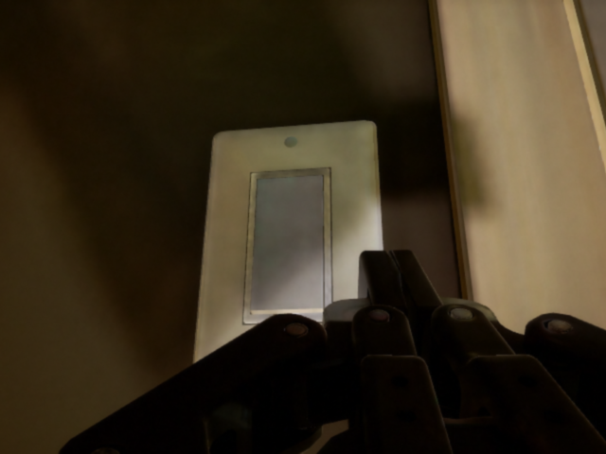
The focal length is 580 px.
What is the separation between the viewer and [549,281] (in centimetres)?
21.2

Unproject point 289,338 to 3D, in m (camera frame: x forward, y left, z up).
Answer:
(0.116, 0.003, -0.022)

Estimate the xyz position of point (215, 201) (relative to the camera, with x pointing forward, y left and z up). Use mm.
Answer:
(249, 38, 11)

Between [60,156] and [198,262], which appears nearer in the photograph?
[198,262]

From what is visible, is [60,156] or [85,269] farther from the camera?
[60,156]

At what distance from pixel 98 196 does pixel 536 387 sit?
0.218m

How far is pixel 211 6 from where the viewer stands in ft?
1.007

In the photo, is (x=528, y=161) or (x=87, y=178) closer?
(x=528, y=161)

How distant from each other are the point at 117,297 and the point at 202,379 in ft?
0.500

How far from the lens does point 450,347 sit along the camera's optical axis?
11.5cm

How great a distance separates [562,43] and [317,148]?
116mm

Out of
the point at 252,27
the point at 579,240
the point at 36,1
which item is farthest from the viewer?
the point at 36,1

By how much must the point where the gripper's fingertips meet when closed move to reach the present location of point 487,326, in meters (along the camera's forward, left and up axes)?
(-0.051, -0.014, -0.005)

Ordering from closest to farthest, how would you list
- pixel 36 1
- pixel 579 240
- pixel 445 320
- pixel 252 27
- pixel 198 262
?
pixel 445 320 → pixel 579 240 → pixel 198 262 → pixel 252 27 → pixel 36 1

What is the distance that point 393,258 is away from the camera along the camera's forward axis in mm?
162

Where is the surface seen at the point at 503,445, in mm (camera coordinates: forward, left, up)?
(92, -31, -34)

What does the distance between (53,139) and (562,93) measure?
0.235m

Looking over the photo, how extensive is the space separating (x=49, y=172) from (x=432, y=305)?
21.0 cm

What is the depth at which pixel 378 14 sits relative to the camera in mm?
288

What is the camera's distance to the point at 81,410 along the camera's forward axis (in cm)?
22.3

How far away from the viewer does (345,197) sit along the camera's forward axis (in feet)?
0.792

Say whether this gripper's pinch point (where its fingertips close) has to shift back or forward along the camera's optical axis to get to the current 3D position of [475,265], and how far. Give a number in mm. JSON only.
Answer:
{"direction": "forward", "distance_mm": 44}

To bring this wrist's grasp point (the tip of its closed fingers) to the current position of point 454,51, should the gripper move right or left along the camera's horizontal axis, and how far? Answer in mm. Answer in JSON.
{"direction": "right", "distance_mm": 42}

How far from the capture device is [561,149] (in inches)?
9.31

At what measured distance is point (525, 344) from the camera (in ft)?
0.401

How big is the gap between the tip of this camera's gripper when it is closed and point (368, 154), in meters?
0.090

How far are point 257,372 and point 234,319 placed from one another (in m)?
0.121
